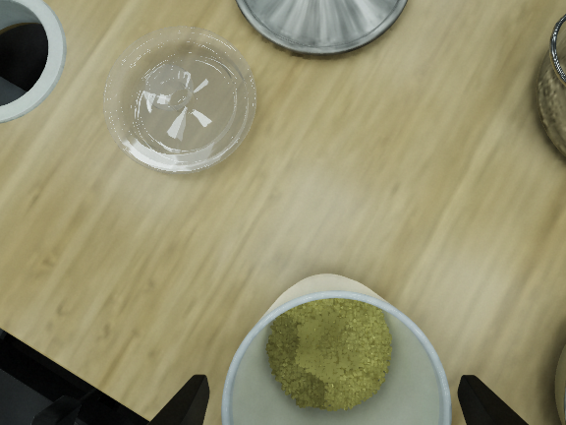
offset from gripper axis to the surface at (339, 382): 0.2 in to the right and 1.6 in down
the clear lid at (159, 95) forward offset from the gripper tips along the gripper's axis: 4.0 in
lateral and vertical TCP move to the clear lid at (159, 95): 3.6 in to the left and 3.6 in up
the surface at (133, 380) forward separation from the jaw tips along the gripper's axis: 2.0 in
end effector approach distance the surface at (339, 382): 1.2 in
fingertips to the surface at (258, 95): 6.6 in
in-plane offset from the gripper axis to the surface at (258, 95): 1.7 in to the left and 3.6 in up
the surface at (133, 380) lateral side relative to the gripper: left
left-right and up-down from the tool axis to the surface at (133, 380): 4.5 in to the left and 2.6 in down
